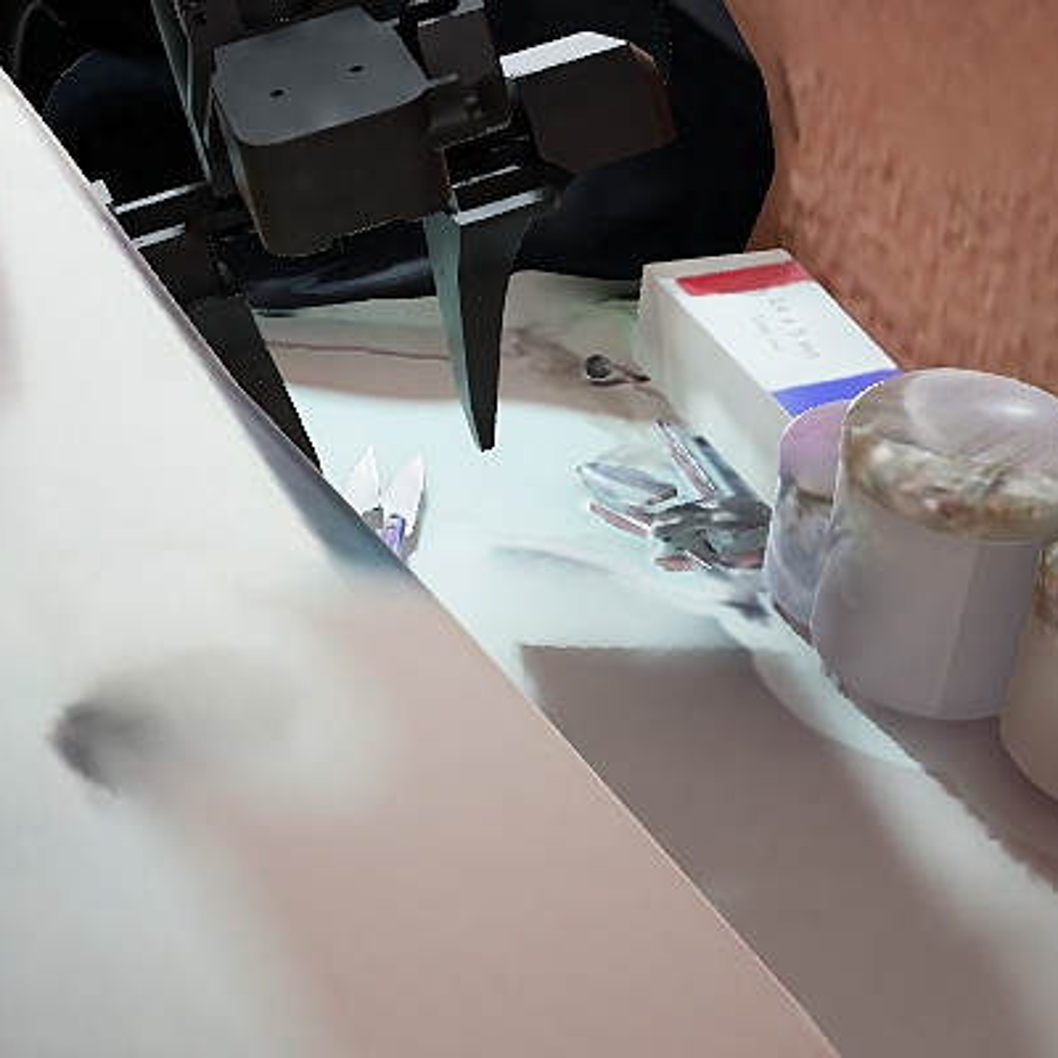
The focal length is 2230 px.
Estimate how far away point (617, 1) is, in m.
0.728
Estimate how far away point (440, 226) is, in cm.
61.5
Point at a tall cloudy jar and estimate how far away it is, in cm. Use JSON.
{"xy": [987, 495], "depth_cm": 57.8}
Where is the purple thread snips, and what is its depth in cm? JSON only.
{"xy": [366, 493], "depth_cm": 68.5}
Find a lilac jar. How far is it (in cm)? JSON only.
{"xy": [815, 429], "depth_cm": 63.9}
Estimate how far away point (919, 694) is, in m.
0.613
